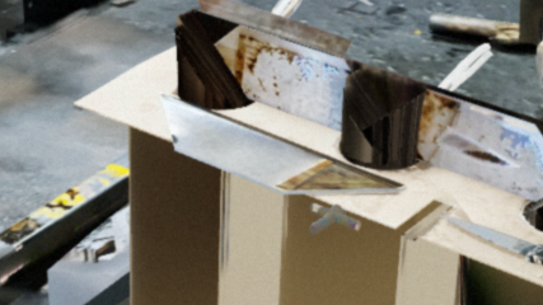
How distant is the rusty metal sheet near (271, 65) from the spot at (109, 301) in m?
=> 0.40m
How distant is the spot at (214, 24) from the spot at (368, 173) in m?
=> 0.26m
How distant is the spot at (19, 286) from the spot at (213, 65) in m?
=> 0.52m
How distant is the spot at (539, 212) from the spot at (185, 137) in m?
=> 0.38m
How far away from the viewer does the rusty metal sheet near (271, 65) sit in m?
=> 1.72m
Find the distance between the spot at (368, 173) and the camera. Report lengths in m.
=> 1.62m
